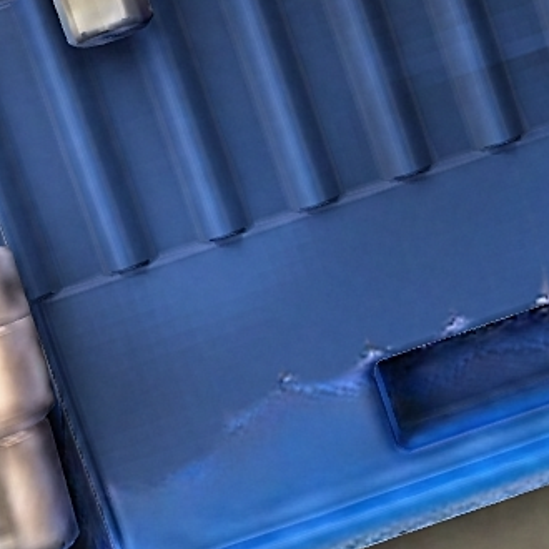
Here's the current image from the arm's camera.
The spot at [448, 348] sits 162 millimetres from the camera.
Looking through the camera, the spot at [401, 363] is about 162 millimetres away.
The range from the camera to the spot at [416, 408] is 163 millimetres.
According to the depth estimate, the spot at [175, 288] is 154 millimetres from the camera.
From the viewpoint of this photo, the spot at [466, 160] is 150 millimetres away.
